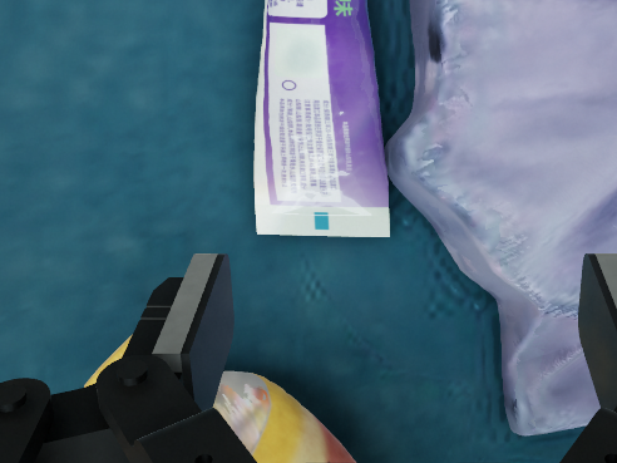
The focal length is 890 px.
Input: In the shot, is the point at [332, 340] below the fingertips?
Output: Yep.
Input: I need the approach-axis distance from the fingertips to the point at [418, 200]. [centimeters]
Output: About 12.4 centimeters.
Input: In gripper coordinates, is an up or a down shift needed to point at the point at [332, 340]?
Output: In the end effector's frame, pointing straight at the point at [332, 340] requires the gripper to move down.
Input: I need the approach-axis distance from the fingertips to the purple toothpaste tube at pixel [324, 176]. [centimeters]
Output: About 12.7 centimeters.
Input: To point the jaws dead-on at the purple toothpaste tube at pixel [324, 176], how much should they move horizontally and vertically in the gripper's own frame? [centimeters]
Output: It's 3.0 centimeters left and 3.6 centimeters down in the gripper's frame.
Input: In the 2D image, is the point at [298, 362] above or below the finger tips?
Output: In the 2D image, the point at [298, 362] is below the finger tips.
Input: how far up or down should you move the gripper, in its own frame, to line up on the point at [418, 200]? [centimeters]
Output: The up/down move of the end effector in its own frame that lines it up with the point at [418, 200] is 4.4 centimeters down.
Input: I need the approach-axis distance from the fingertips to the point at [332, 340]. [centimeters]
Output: About 12.1 centimeters.
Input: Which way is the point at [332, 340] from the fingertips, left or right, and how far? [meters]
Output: My estimate is 0.028 meters left.
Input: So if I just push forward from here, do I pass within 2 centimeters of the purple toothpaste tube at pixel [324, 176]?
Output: nope
